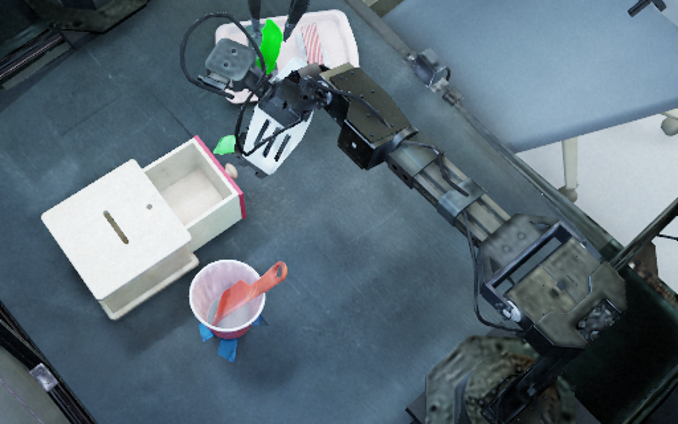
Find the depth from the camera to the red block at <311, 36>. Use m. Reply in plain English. Estimated at 1.42 meters.
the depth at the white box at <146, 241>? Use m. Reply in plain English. 1.20 meters, roughly.
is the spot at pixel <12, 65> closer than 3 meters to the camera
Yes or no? yes
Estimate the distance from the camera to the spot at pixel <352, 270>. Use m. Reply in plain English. Roughly 1.31 meters from the viewpoint.
